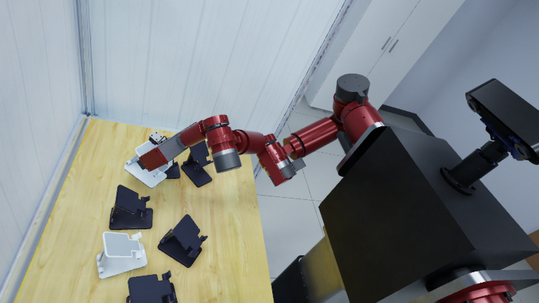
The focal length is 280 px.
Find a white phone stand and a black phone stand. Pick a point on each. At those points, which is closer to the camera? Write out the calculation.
White phone stand: pixel (115, 249), depth: about 63.6 cm
Black phone stand: pixel (184, 240), depth: about 71.7 cm
Depths: 63.6 < 71.7
Closer: white phone stand
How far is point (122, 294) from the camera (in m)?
0.67
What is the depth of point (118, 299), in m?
0.66
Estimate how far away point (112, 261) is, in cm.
70.3
